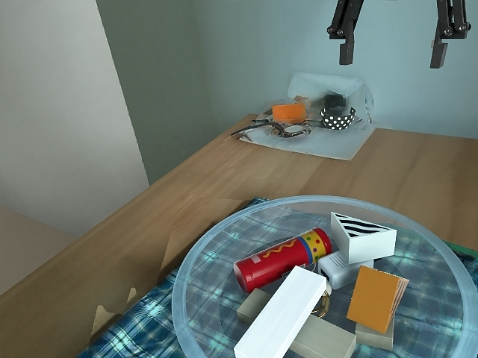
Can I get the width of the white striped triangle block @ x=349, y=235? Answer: 0.037 m.
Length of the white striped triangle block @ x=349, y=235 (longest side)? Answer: 0.056 m.
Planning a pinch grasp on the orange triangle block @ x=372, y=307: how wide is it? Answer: 0.033 m.
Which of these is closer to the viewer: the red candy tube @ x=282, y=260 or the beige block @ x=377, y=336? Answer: The beige block.
